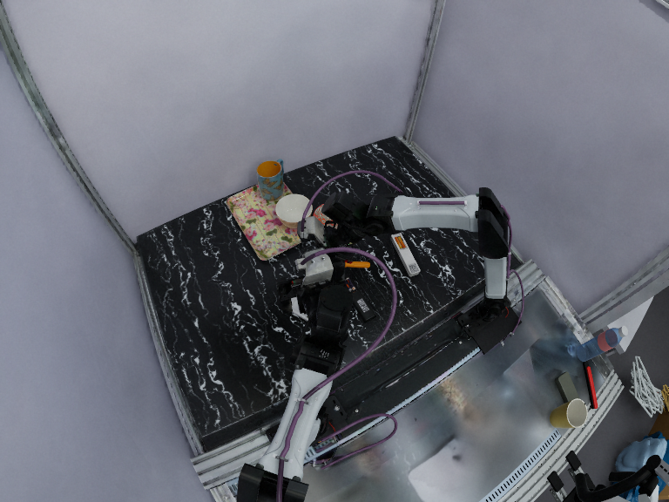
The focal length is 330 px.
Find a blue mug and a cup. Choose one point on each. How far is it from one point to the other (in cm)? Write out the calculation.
Blue mug: at (271, 178), depth ≈ 101.3 cm
Cup: at (568, 413), depth ≈ 72.2 cm
Offset in the image plane ≈ 114.1 cm
Depth offset = 101.3 − 72.2 = 29.1 cm
Total distance = √(offset in the image plane² + depth offset²) = √(114.1² + 29.1²) = 117.8 cm
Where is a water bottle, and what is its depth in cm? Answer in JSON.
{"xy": [614, 336], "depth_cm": 68.9}
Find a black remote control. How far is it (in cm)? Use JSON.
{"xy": [362, 308], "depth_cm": 90.6}
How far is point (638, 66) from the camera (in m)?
0.457
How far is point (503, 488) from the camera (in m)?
0.643
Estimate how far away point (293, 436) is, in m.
0.410
